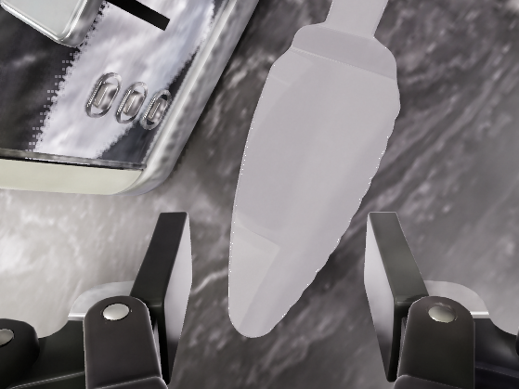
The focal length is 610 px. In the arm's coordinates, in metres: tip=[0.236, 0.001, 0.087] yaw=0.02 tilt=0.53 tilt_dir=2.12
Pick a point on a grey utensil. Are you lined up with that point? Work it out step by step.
Grey utensil: at (355, 111)
Spot straight below the gripper: (343, 221)
Error right in the picture ≈ 0.005 m
Error up in the picture ≈ 0.045 m
Picture right, in the arm's axes = (cos(yaw), sin(yaw)) = (cos(0.02), sin(0.02)) = (1.000, 0.020)
Picture up, in the arm's axes = (-sin(yaw), cos(yaw)) = (-0.020, 1.000)
Move = error right * picture right + error up * picture up = 0.005 * (1.000, 0.020) + 0.045 * (-0.020, 1.000) = (0.004, 0.045) m
New position = tip + move = (0.236, 0.001) + (0.004, 0.045) = (0.240, 0.046) m
Length of the move = sqrt(0.004^2 + 0.045^2) = 0.045 m
Lined up (within 0.02 m)? 0.045 >= 0.02, so no
